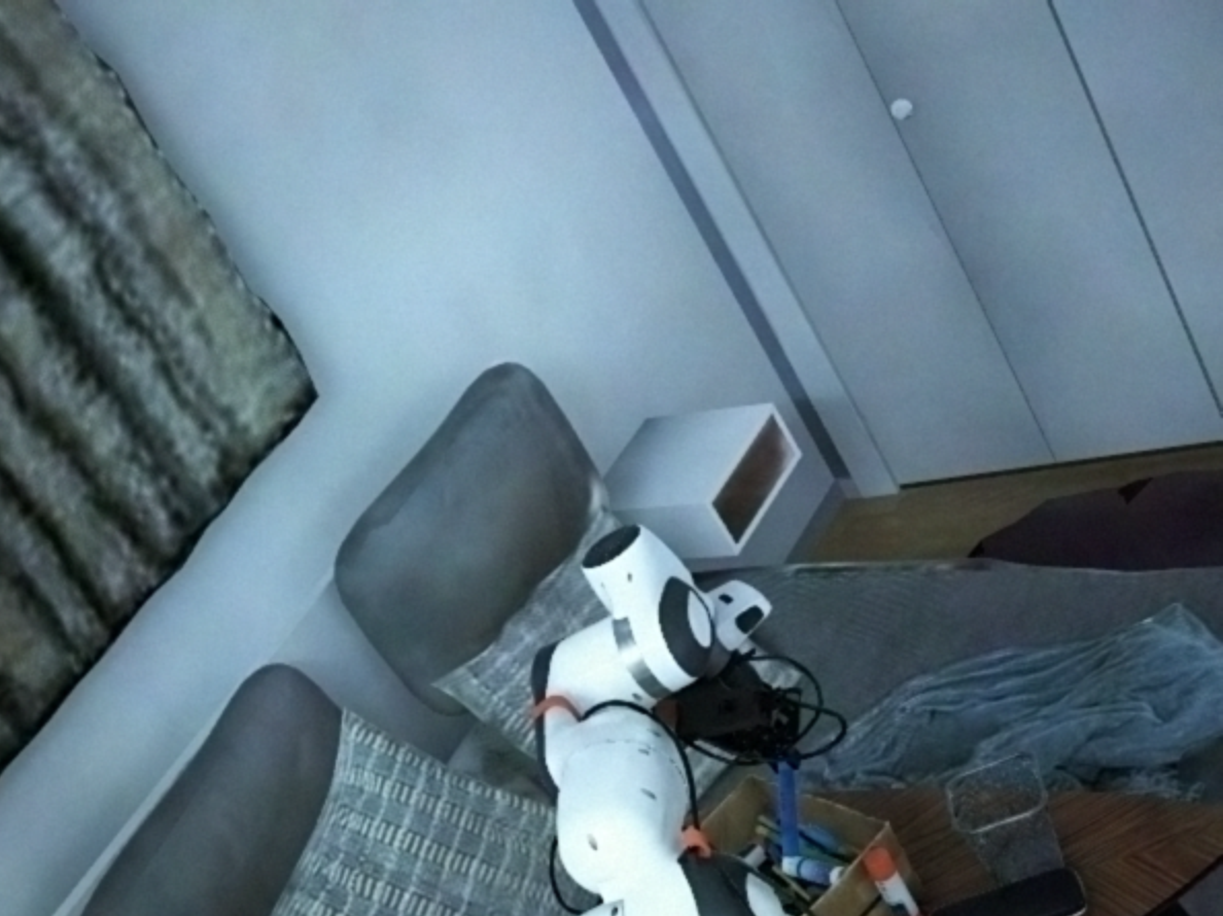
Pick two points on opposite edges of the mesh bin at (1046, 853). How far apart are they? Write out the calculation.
True span ≈ 9.2 cm
Edge pixels: (957, 835), (1046, 807)
Span in the image = √((1046 - 957)² + (835 - 807)²) = 93 px
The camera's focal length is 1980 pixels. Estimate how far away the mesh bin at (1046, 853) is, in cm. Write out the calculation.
Depth = focal length × true span / span in the image = 1980 × 9.2 / 93 = 195.9 cm
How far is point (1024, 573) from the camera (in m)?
3.285
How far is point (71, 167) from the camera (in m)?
3.047
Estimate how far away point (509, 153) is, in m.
3.798
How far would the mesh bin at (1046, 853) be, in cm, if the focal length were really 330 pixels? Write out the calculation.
Depth = focal length × true span / span in the image = 330 × 9.2 / 93 = 32.6 cm
